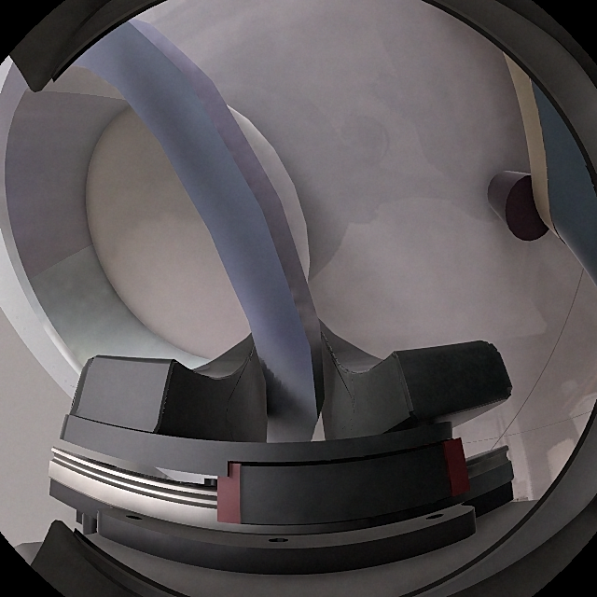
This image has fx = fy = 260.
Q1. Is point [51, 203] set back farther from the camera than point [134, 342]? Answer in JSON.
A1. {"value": false}

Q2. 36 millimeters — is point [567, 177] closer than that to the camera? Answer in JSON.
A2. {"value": false}

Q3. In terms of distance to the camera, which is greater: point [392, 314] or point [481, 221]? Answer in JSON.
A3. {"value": "point [392, 314]"}

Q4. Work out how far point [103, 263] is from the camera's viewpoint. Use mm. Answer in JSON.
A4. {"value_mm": 280}

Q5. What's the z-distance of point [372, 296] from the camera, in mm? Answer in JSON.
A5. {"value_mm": 241}

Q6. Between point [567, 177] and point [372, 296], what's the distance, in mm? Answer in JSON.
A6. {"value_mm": 192}

